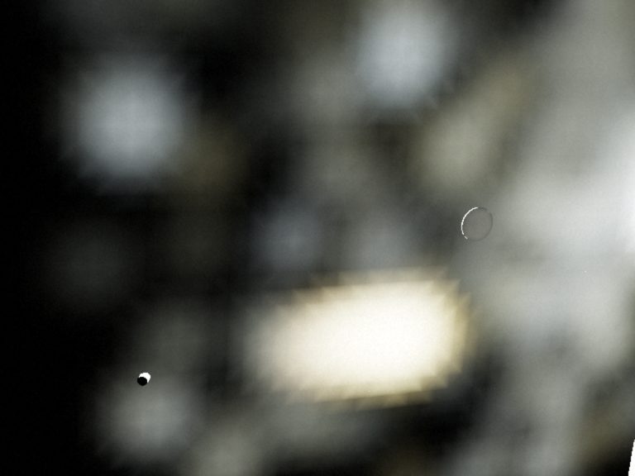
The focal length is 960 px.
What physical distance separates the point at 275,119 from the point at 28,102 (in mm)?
286

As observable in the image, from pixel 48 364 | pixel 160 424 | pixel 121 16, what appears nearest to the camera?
pixel 121 16

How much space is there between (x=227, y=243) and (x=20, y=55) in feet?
1.07

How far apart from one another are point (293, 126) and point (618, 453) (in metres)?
0.78

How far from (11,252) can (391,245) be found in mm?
476

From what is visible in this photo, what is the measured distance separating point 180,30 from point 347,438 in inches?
23.56

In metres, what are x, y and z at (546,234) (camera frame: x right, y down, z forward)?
(0.322, -0.005, 1.354)

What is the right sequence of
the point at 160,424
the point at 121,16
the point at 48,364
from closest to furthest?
the point at 121,16
the point at 48,364
the point at 160,424

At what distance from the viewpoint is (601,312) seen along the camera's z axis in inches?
56.39

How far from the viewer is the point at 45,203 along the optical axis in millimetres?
1085

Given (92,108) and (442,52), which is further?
(442,52)

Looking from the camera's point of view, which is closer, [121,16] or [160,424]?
[121,16]

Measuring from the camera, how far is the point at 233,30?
3.631 feet

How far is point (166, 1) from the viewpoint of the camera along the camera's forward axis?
1.07 m

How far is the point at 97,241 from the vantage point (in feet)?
3.67

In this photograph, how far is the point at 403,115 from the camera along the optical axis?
1.22 metres

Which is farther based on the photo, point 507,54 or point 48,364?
point 507,54

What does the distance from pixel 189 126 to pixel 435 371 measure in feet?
1.65

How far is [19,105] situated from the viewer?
1.04 meters

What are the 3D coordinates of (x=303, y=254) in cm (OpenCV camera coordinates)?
(-1.7, 2.1, 122.3)

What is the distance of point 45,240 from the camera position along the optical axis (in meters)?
1.10

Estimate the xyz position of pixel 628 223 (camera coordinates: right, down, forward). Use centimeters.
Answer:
(45.3, -2.1, 140.2)

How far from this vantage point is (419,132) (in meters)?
1.23
